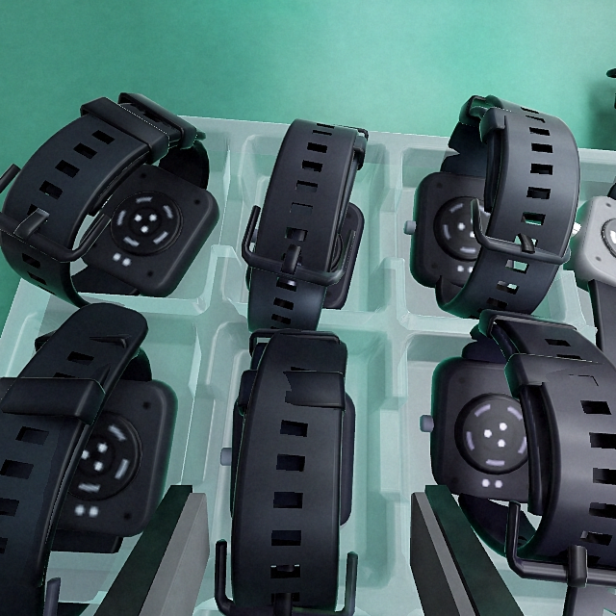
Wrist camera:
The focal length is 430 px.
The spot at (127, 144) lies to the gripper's left.
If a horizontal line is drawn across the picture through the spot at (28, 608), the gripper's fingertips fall above it.
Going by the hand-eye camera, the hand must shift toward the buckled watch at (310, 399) up.
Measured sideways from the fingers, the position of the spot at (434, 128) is 5.6 cm to the right.
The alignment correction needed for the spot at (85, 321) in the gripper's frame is 5.6 cm to the left and 3.2 cm up.
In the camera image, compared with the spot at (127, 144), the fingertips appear lower.
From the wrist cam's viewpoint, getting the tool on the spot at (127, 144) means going up.
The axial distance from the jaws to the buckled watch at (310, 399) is 1.0 cm.
